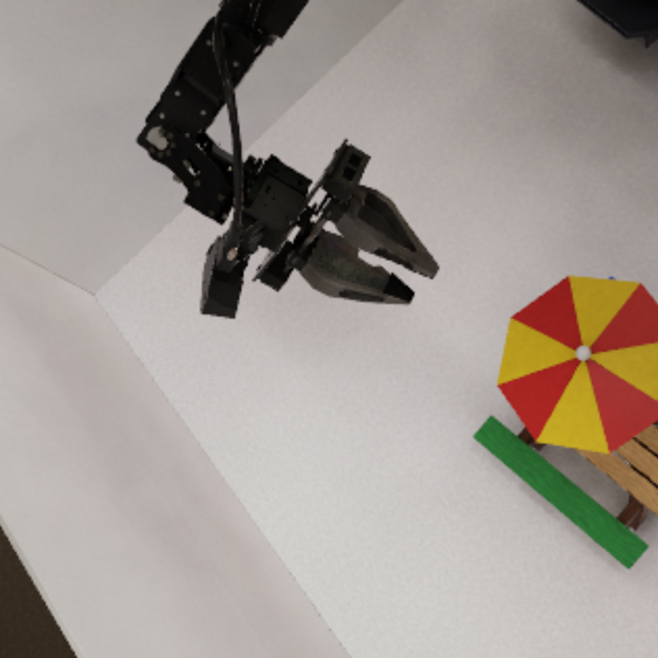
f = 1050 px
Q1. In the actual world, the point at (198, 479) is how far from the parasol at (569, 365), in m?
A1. The distance of the point at (198, 479) from the parasol at (569, 365) is about 0.459 m.

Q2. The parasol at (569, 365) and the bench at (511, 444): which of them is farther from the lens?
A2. Between the parasol at (569, 365) and the bench at (511, 444), the greater distance from the camera belongs to the bench.

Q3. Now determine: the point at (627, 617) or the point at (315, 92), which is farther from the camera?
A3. Comparing the point at (315, 92) and the point at (627, 617), the more distant object is the point at (315, 92).

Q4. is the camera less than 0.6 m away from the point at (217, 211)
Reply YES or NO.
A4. NO

